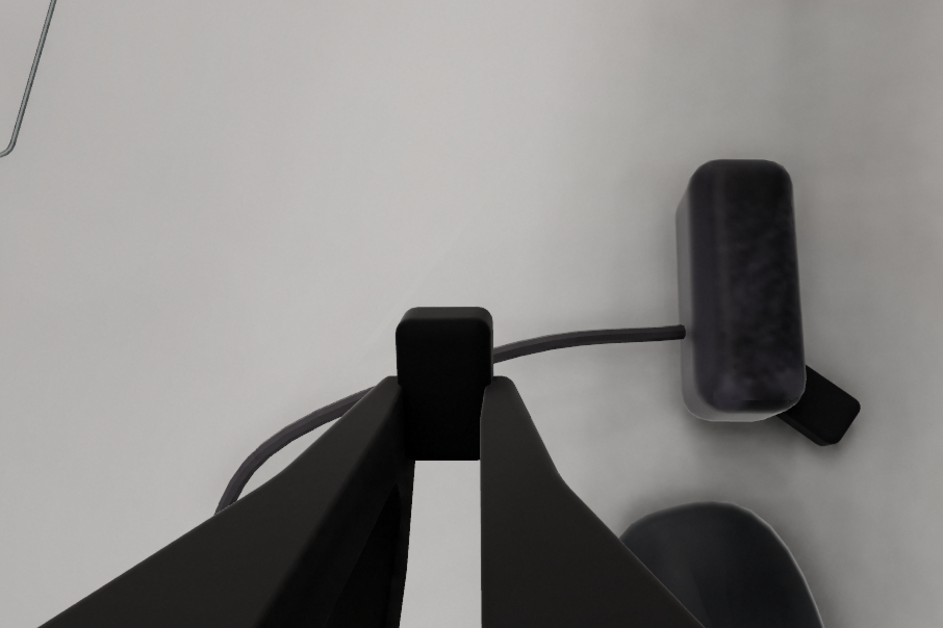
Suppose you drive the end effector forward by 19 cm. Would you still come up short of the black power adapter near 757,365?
no
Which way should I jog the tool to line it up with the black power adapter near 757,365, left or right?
right
